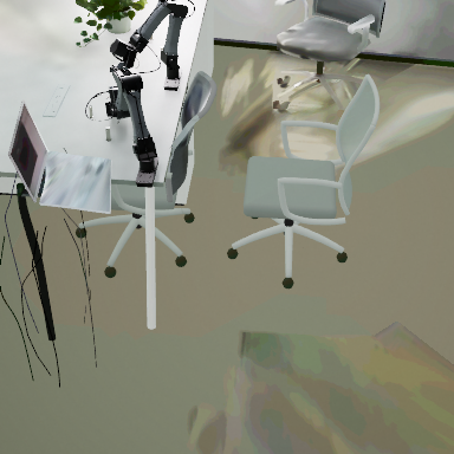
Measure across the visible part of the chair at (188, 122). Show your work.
Actual size ≈ 69.7 cm
Endpoints: (172, 215), (197, 72)
Size in the image = sqrt((197 - 172)^2 + (215 - 72)^2) = 145 px
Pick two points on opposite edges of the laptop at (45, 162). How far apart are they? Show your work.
Actual size ≈ 42.1 cm
Endpoints: (11, 139), (110, 207)
Size in the image = sqrt((110 - 11)^2 + (207 - 139)^2) = 120 px
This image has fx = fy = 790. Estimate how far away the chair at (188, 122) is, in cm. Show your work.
Depth = focal length * actual size / size in the image = 790 * 69.7 / 145 = 379.7 cm
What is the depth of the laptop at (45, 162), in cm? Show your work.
Depth = focal length * actual size / size in the image = 790 * 42.1 / 120 = 277.2 cm
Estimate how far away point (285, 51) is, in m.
5.045
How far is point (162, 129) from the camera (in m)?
3.638
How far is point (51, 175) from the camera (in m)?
3.010
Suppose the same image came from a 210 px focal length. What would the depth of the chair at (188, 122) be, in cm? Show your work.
Depth = focal length * actual size / size in the image = 210 * 69.7 / 145 = 100.9 cm
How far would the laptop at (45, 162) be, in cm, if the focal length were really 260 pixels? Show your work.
Depth = focal length * actual size / size in the image = 260 * 42.1 / 120 = 91.2 cm
